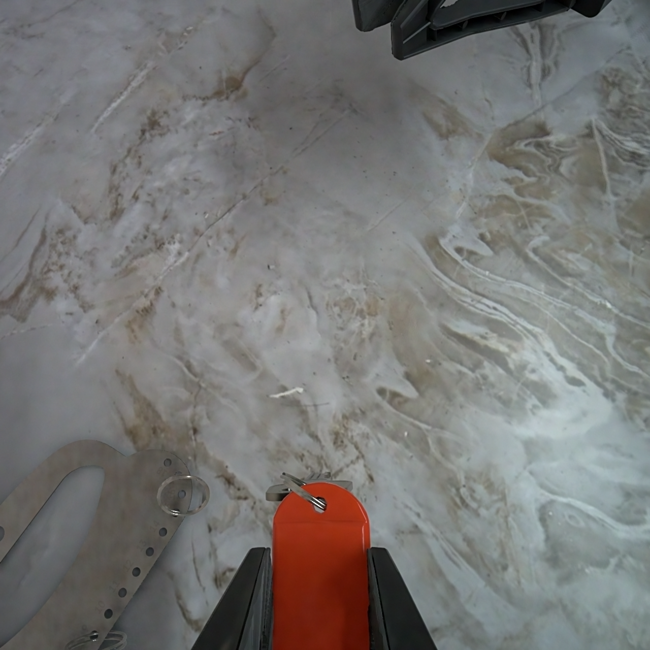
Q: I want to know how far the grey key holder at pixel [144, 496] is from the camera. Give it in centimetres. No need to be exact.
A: 21
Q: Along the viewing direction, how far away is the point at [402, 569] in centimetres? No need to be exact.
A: 19
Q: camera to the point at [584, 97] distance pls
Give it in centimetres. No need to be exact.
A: 27
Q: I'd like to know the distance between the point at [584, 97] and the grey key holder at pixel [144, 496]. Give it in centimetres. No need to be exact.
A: 35
